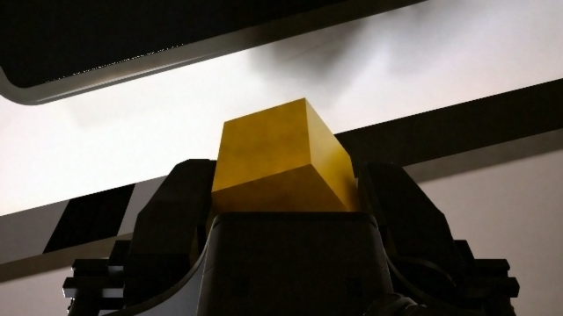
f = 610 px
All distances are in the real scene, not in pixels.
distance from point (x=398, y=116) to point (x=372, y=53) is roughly 2.6 cm
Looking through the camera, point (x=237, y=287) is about 8.6 cm away.
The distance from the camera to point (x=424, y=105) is 22.0 cm.
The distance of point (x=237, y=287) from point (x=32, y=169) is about 16.9 cm.
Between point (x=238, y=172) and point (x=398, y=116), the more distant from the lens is point (x=398, y=116).
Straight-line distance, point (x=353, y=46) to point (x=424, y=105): 3.5 cm.
